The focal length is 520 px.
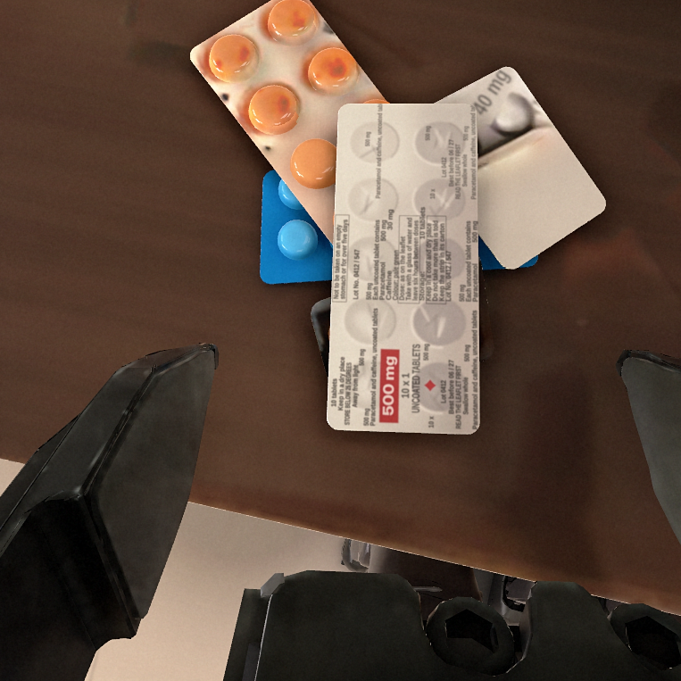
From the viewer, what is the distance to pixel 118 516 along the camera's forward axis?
66mm

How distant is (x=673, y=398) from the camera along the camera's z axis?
0.290 ft

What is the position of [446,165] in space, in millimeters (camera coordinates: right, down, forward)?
(32, -53, 158)

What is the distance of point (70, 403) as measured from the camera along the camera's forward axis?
0.564 feet

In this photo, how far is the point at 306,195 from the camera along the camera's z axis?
0.560ft

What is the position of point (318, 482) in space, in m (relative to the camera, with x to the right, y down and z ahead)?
(-0.007, 0.046, 0.167)

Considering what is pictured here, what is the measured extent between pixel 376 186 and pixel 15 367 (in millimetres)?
133

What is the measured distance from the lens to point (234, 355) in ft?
0.568

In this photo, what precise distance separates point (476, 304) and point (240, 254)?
0.080 m

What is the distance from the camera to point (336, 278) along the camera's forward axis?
0.506 ft

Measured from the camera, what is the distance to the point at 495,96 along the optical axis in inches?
6.87

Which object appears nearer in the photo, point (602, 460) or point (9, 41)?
point (602, 460)

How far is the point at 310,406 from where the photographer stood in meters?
0.170

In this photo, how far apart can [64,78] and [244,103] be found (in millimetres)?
69

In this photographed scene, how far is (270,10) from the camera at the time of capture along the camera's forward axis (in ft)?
0.603

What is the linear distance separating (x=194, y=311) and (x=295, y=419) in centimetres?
5.0

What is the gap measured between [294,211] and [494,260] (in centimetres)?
6.9

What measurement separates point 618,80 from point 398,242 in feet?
0.348

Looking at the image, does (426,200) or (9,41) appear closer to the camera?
(426,200)

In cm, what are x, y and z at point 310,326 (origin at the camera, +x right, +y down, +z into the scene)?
(-1.0, -0.5, 17.4)

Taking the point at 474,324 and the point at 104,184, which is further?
the point at 104,184
